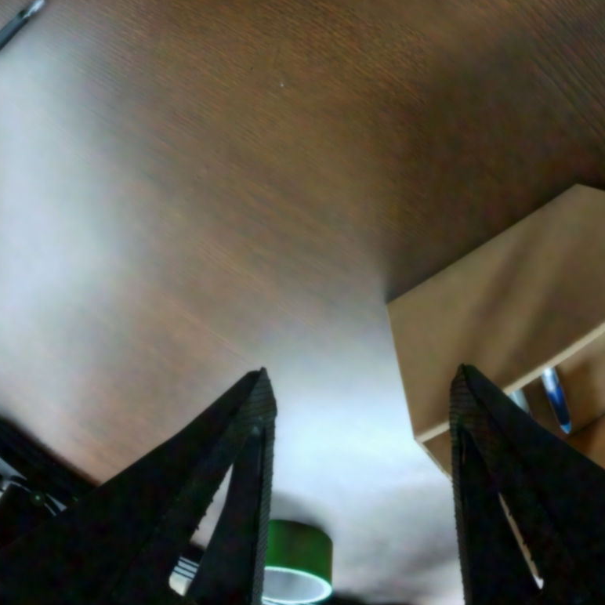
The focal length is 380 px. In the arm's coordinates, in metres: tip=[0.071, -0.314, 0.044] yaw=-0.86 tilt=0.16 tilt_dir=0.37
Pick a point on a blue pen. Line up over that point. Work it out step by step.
Blue pen: pixel (555, 395)
Going straight down, the gripper lands at: (352, 252)
Gap right in the image ≈ 0.128 m
Gap up in the image ≈ -0.101 m
Image right, in the arm's axes = (cos(yaw), sin(yaw)) = (cos(-0.86), sin(-0.86)) = (0.652, -0.758)
Image up, in the arm's axes = (-sin(yaw), cos(yaw)) = (0.758, 0.652)
Move = gap right × image right + gap up × image up = 0.128 × (0.652, -0.758) + (-0.101) × (0.758, 0.652) = (0.007, -0.163) m
Goal = tip + move = (0.071, -0.314) + (0.007, -0.163) = (0.078, -0.477) m
Distance to move = √(0.007² + (-0.163)²) = 0.163 m
Lined up to begin with (within 0.02 m)? 0.163 ≥ 0.02, so no
